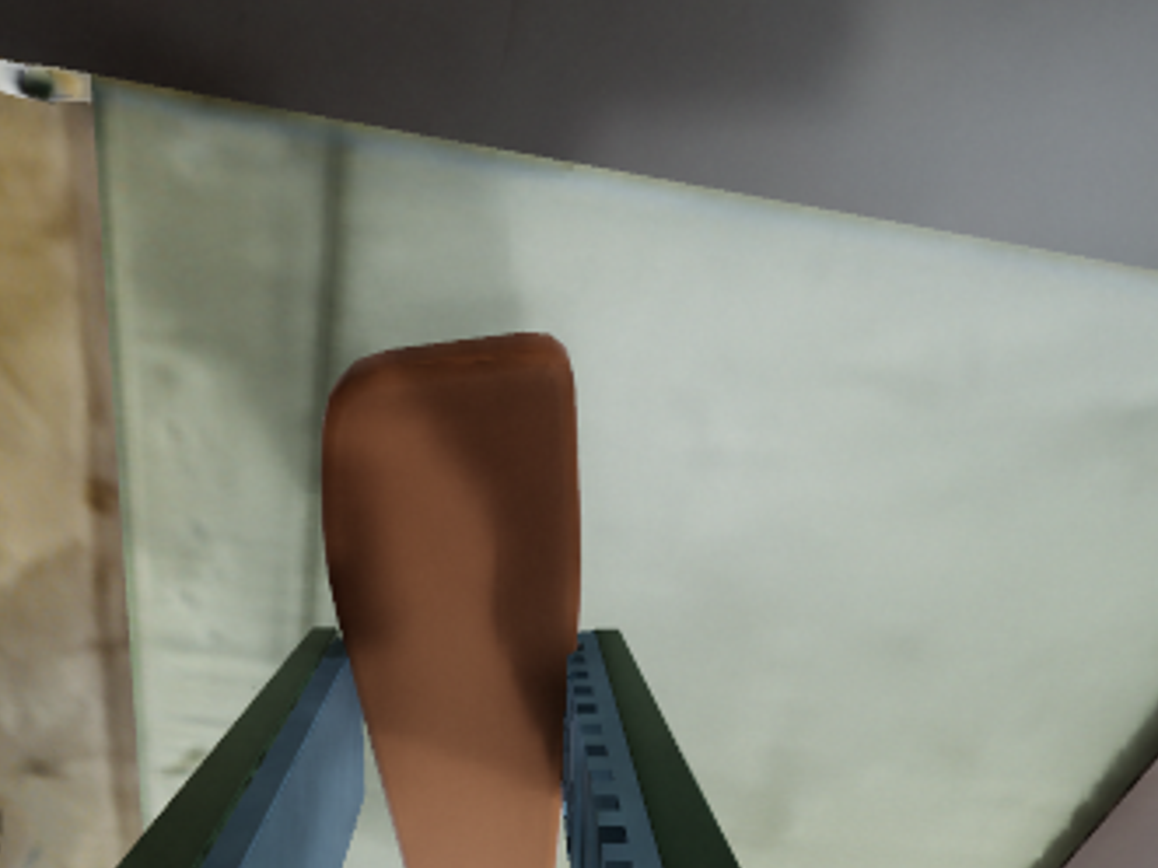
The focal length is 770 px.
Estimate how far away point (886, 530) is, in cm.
14.4
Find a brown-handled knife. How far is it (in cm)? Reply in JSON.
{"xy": [456, 453], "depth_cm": 7.8}
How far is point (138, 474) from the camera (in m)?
0.137
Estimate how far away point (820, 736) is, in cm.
16.8
